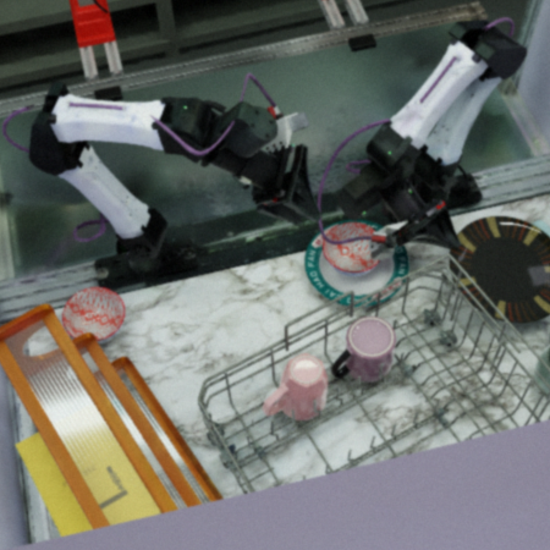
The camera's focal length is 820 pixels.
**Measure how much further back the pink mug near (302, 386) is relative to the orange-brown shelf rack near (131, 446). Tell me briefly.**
0.7ft behind.

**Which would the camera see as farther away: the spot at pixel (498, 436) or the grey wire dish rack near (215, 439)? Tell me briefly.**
Farther: the grey wire dish rack near (215, 439)

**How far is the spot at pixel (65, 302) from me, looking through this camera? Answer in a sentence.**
It's roughly 5.3ft from the lens.

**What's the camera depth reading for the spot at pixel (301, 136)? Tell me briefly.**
6.0ft or so.

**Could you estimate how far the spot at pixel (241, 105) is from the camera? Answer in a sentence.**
It's about 4.0ft away.

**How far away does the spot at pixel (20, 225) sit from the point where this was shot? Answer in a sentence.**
It's about 5.6ft away.

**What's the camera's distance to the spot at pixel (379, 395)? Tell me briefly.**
Roughly 4.9ft.

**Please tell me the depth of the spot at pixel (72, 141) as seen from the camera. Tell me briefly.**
4.3ft.

